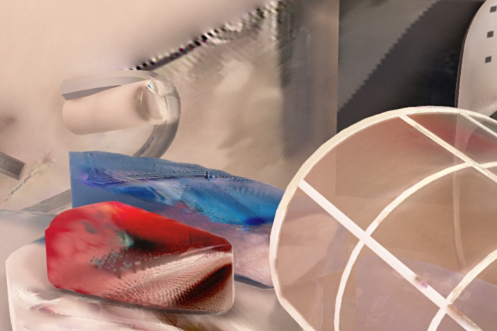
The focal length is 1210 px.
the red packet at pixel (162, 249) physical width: 66 mm.
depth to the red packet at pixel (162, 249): 834 mm.
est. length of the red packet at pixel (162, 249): 139 mm.
